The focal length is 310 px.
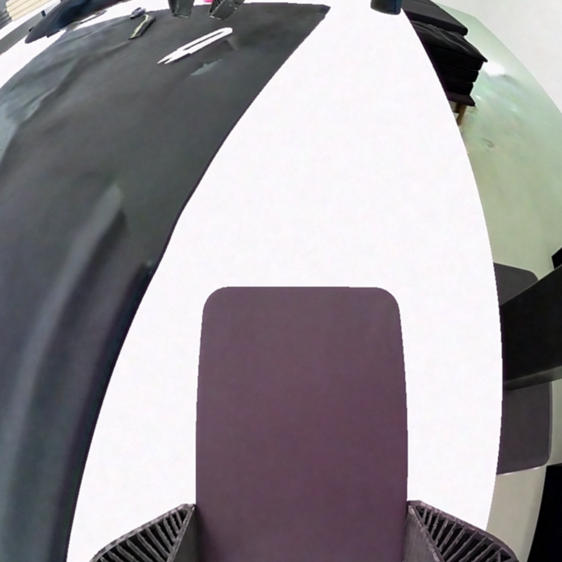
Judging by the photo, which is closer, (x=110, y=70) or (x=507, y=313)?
(x=110, y=70)

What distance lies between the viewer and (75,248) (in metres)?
0.159

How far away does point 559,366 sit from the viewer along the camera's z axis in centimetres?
30.4

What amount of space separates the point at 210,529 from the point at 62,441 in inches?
3.61

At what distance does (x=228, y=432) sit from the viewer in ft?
0.317

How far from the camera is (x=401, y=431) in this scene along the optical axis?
0.310 ft

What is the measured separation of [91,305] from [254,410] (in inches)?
4.15

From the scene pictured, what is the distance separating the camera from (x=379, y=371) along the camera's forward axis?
0.104 meters

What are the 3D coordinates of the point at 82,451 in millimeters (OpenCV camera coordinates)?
(-99, 82, 112)

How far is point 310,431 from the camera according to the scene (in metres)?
0.096

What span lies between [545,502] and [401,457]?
1.252 m

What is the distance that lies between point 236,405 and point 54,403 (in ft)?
0.344

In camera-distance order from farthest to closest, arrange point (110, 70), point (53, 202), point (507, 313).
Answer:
point (507, 313) > point (110, 70) > point (53, 202)

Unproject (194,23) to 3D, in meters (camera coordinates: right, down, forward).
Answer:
(-0.126, -0.375, 0.322)

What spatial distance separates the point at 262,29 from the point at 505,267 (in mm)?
817

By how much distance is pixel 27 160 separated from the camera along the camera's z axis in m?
0.204

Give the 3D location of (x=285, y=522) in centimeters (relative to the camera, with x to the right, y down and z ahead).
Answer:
(0.1, 8.3, 8.3)

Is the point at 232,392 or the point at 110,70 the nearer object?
the point at 232,392

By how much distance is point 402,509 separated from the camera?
0.082 metres

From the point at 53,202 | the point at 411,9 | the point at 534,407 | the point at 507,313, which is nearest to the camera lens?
the point at 53,202

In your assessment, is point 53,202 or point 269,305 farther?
point 53,202

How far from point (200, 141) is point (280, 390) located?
0.174 meters

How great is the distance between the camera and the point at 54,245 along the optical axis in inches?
6.33
